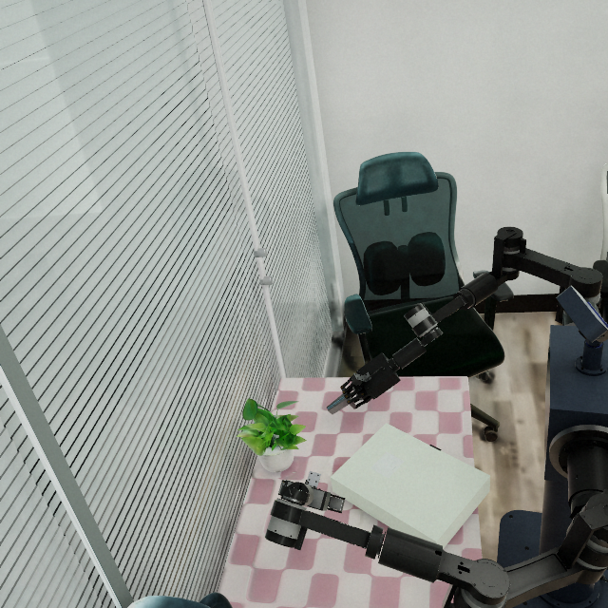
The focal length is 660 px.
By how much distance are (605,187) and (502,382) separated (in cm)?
98.6

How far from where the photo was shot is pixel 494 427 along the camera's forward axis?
277.2 cm

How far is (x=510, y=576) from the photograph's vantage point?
1.226 metres

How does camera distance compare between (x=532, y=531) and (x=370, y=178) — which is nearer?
(x=532, y=531)

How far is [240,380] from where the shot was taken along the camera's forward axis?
193.7 centimetres

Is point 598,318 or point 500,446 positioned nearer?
point 598,318

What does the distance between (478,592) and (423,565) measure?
3.99 inches

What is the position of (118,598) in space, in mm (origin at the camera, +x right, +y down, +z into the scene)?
(-308, 488, 1092)

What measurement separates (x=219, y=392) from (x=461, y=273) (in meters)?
1.506

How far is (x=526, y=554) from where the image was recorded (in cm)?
204.3

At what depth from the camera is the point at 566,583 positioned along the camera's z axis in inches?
49.35

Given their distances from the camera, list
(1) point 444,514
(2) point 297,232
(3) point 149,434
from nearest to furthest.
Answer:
1. (3) point 149,434
2. (1) point 444,514
3. (2) point 297,232

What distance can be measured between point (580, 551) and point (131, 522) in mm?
836

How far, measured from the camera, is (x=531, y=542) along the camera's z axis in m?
2.073

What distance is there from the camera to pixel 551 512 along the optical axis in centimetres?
172.9

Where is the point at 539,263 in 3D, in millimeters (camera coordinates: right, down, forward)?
(669, -115, 1872)

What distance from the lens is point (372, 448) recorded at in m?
1.761
